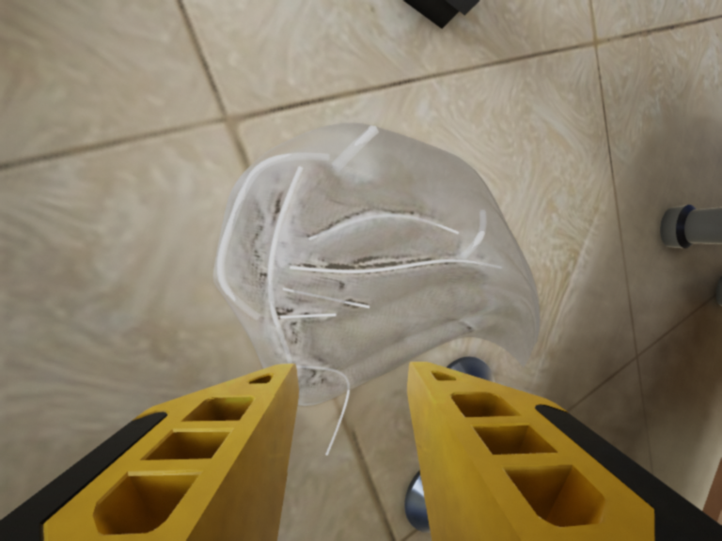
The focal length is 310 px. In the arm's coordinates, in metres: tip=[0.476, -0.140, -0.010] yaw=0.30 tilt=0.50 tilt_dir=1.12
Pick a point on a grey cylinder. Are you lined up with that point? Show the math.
Grey cylinder: pixel (688, 232)
Spot straight below the gripper: (304, 320)
Error right in the picture ≈ 0.359 m
Error up in the picture ≈ 0.044 m
Picture right, in the arm's axes = (cos(yaw), sin(yaw)) = (cos(0.30), sin(0.30)) = (0.955, 0.296)
Picture up, in the arm's axes = (-sin(yaw), cos(yaw)) = (-0.296, 0.955)
Move = error right * picture right + error up * picture up = 0.359 * (0.955, 0.296) + 0.044 * (-0.296, 0.955) = (0.330, 0.148) m
Target = tip + move = (0.476, -0.140) + (0.330, 0.148) = (0.806, 0.008) m
Distance to move = sqrt(0.330^2 + 0.148^2) = 0.362 m
Lined up (within 0.02 m)? 0.362 >= 0.02, so no
